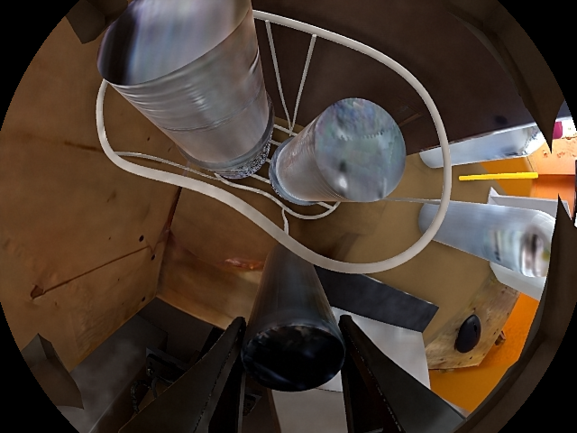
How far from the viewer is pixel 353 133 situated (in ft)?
0.253

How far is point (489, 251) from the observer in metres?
0.120

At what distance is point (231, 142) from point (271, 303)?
0.079m

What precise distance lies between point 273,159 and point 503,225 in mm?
211

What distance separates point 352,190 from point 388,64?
0.188 ft

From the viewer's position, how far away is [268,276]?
124 millimetres

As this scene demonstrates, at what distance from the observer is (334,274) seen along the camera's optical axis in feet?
0.765

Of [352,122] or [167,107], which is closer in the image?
[167,107]

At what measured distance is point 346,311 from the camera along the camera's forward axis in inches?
9.40

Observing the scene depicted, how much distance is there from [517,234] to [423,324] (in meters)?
0.224

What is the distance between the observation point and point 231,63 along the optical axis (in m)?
0.045

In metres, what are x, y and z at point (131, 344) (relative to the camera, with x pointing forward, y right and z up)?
(1.153, -1.329, -1.077)

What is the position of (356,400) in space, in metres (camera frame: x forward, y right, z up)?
(0.061, 0.029, -0.080)

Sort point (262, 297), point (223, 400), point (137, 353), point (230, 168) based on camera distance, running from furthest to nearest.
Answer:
point (137, 353) → point (230, 168) → point (262, 297) → point (223, 400)

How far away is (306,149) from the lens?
0.085 metres

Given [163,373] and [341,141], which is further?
[163,373]

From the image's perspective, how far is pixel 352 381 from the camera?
2.67 inches
